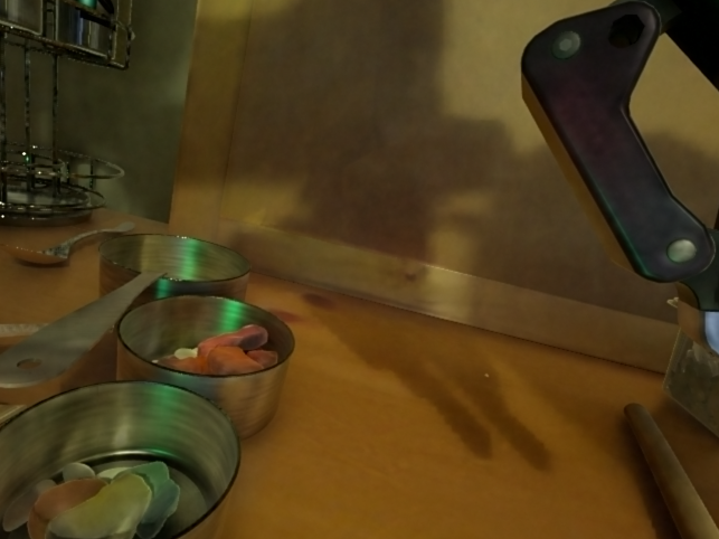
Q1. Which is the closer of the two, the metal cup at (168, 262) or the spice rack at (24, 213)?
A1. the metal cup

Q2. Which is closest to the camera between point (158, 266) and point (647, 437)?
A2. point (647, 437)

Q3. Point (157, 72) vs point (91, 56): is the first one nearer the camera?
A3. no

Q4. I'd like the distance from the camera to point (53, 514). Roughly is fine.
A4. 9 cm

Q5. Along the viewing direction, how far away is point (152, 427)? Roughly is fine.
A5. 13 cm

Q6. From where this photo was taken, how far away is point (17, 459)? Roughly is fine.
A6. 10 cm

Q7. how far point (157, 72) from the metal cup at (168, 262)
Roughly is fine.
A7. 26 cm

